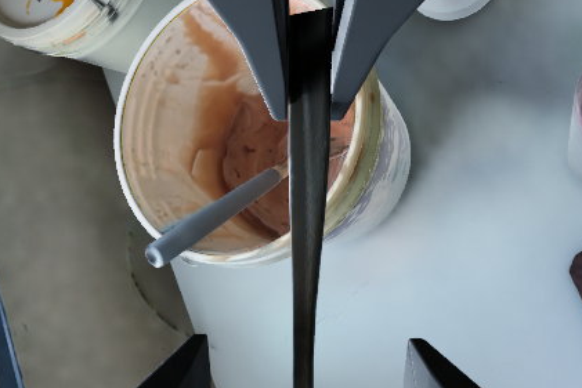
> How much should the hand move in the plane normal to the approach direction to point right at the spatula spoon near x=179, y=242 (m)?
0.075m left / 0.106m down
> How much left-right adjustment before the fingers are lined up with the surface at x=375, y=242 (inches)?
3.0in right
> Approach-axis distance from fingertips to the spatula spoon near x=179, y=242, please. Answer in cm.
around 22.0cm
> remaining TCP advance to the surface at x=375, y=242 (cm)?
around 35.7cm
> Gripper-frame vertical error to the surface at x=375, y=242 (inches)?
7.2in down
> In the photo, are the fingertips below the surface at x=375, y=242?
yes
